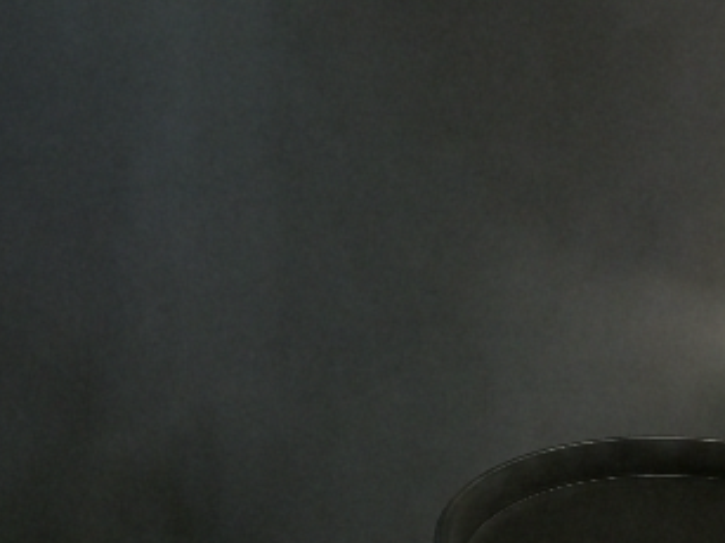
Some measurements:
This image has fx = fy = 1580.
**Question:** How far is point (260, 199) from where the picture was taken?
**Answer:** Somewhere near 206 mm.

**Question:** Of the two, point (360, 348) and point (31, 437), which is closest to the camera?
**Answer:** Point (31, 437) is nearer.

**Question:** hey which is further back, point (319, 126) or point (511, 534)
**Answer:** I think point (319, 126).

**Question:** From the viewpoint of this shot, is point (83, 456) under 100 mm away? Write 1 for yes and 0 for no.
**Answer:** 0

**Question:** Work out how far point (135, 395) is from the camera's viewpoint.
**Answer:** Roughly 185 mm from the viewpoint.

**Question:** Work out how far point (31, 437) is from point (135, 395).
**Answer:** roughly 19 mm

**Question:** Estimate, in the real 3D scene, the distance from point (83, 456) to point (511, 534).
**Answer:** Just about 49 mm.

